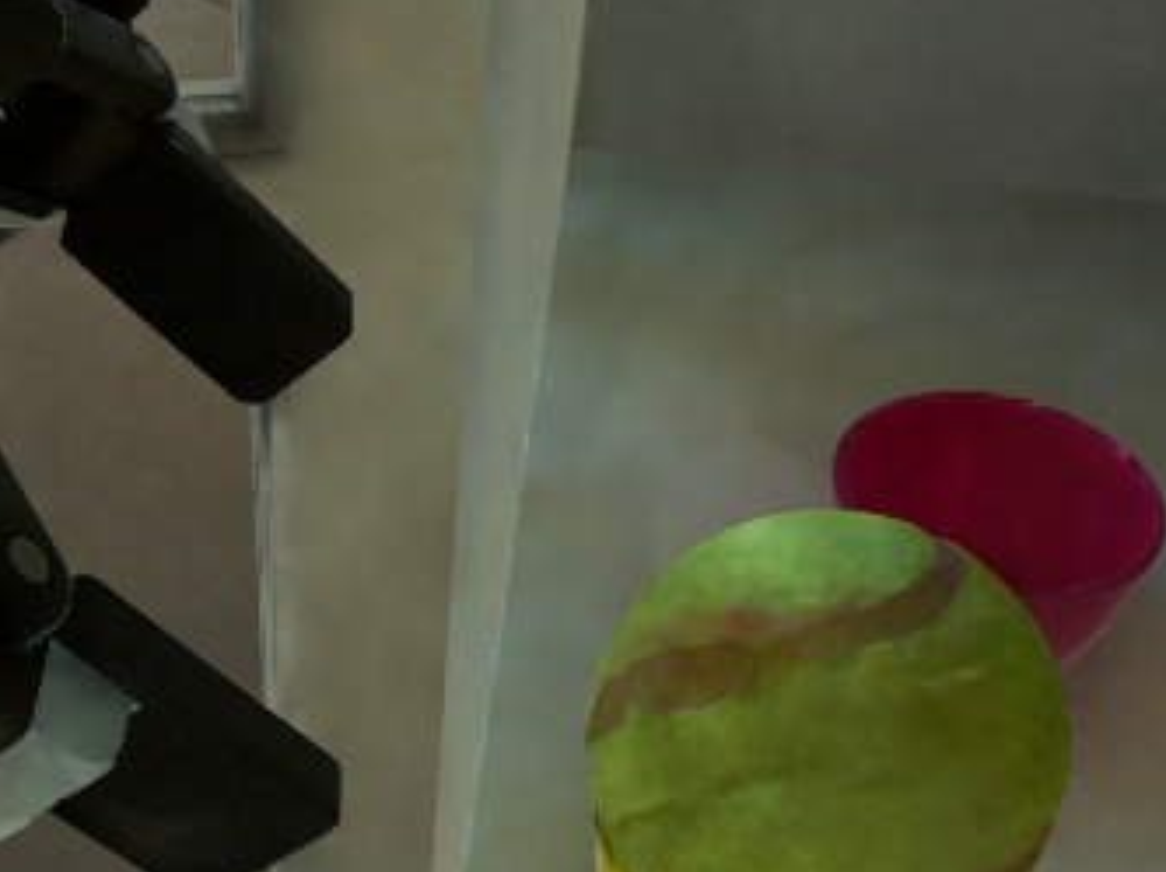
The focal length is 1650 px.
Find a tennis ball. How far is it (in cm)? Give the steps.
Position in the image: (824, 793)
Opposite edges: (584, 740), (1071, 740)
Size in the image = 1071 - 584 = 487 px
Actual size ≈ 6.1 cm
Depth = focal length * actual size / size in the image = 1650 * 6.1 / 487 = 20.7 cm
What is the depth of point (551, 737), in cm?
29.7
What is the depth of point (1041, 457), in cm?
31.7
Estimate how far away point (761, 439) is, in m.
0.361
